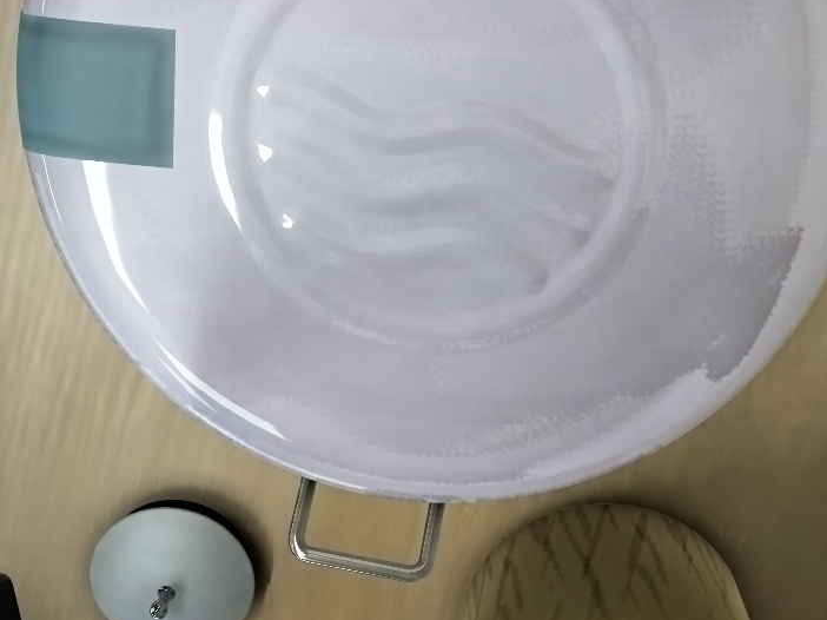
How far left or right of the fingertips is the pale canister at [468, 239]? Use cm. left 0.2 centimetres
What's the along-axis gap between the gripper tips and the pale canister at [468, 239]? Use cm. roughly 1.9 centimetres
How much approach distance remains between the fingertips and pixel [18, 541]? Use cm. roughly 16.3 centimetres
Need the left-right offset of pixel [422, 355] wrt the fingertips. Use cm. left 0.7 centimetres
Right or left: which way to slide the gripper toward pixel [821, 26]? right
